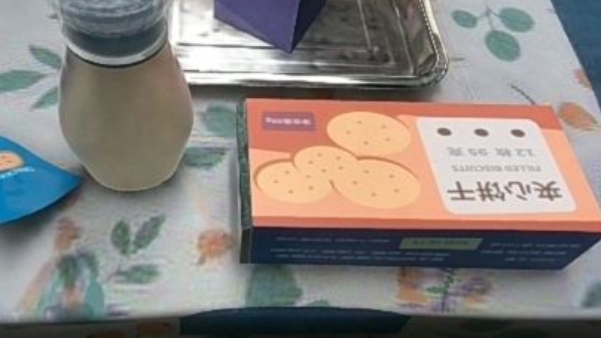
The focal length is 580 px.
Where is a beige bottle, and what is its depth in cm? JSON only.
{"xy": [121, 118], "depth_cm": 28.9}
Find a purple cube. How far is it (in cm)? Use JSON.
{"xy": [272, 2], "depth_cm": 40.5}
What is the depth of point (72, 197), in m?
0.345
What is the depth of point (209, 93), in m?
0.406
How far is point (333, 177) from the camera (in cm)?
32.0
